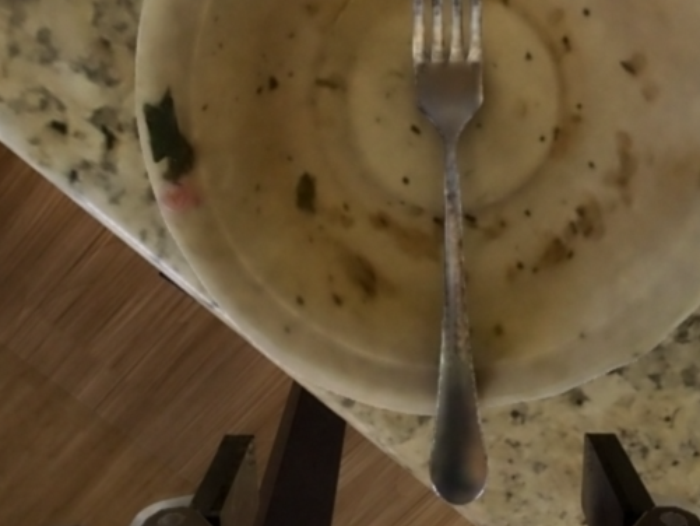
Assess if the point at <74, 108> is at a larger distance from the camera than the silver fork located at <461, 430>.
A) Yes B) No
A
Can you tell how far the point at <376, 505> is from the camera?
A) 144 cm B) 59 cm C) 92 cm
A
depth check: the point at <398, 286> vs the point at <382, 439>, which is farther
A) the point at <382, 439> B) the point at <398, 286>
A
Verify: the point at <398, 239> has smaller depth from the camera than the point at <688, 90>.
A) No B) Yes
A
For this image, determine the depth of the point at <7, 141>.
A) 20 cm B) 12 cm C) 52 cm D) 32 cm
D
